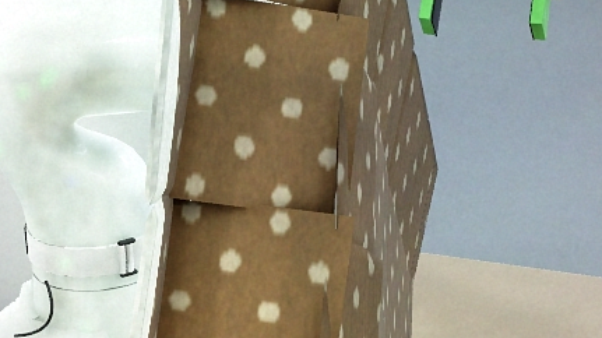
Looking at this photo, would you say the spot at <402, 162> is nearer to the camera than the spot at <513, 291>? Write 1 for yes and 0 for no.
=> 1
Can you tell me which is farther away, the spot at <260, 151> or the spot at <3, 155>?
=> Looks like the spot at <3, 155>.
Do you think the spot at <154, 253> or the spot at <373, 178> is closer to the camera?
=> The spot at <154, 253>, by the look of it.
